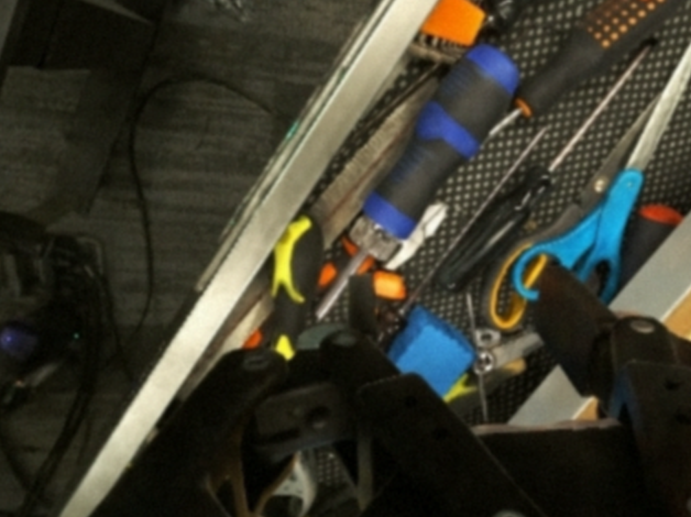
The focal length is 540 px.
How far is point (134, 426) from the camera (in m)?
0.30
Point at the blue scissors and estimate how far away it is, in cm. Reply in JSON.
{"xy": [609, 217], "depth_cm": 34.9}
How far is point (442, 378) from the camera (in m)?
0.36
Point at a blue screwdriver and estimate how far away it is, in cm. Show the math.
Location: (446, 151)
Opposite edges: (317, 315), (504, 54)
Apparent size = √((504 − 317)² + (315 − 54)²) = 321 px
Real size ≈ 17.9 cm
Depth = focal length × real size / apparent size = 540 × 17.9 / 321 = 30.1 cm
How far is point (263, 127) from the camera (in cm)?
101.6
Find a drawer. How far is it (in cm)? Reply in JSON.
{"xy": [255, 220], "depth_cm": 27.0}
